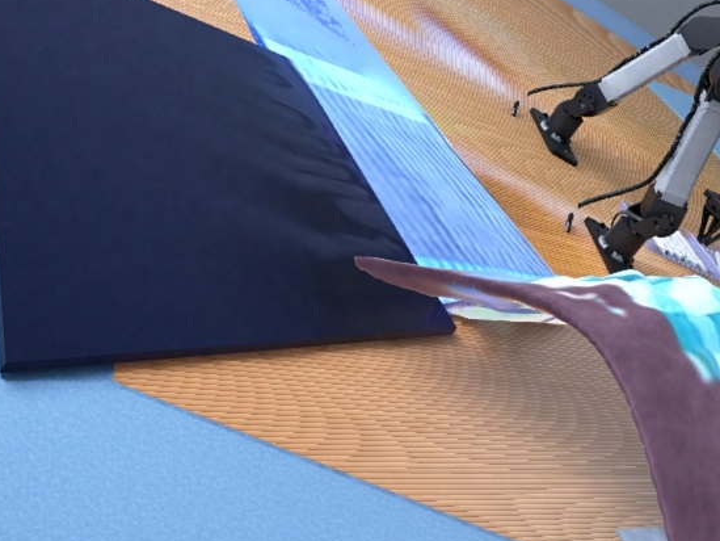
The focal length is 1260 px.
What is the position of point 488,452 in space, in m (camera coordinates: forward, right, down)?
(1.400, 0.143, 0.203)

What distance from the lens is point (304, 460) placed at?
119.4 cm

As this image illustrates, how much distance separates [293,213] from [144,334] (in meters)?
0.42

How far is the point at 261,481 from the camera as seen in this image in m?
1.13

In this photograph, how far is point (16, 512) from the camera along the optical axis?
940 millimetres

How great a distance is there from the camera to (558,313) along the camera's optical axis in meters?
1.41

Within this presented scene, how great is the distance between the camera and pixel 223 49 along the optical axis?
1864mm

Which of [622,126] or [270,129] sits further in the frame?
[622,126]

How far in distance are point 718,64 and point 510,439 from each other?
2.946ft

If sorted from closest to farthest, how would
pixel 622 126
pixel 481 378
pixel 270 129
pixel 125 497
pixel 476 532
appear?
pixel 125 497
pixel 476 532
pixel 481 378
pixel 270 129
pixel 622 126

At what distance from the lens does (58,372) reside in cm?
109.3

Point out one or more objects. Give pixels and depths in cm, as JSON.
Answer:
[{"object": "dark rectangular panel", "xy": [180, 163], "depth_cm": 149.5}]

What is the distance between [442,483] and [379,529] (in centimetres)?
14.0

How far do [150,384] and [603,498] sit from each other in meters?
0.60

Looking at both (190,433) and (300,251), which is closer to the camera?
(190,433)

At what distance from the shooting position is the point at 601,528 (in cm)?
141.0

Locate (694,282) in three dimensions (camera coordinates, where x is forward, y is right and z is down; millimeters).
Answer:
(1779, 480, 18)

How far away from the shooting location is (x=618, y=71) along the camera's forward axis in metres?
2.48
